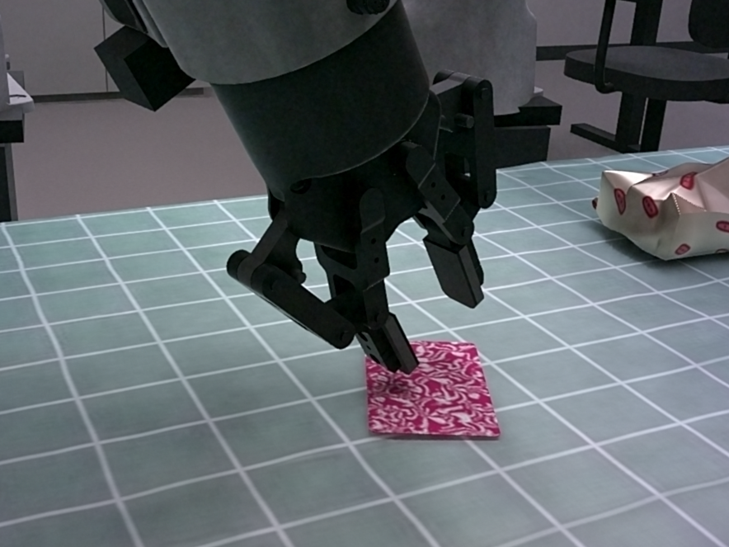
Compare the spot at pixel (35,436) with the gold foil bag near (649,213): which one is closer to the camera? the spot at pixel (35,436)
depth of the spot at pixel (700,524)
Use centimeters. roughly 35.8 cm
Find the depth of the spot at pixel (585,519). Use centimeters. roughly 35.7 cm
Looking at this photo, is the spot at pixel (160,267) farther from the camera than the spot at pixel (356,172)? yep
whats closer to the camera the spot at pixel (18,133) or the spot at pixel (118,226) the spot at pixel (118,226)
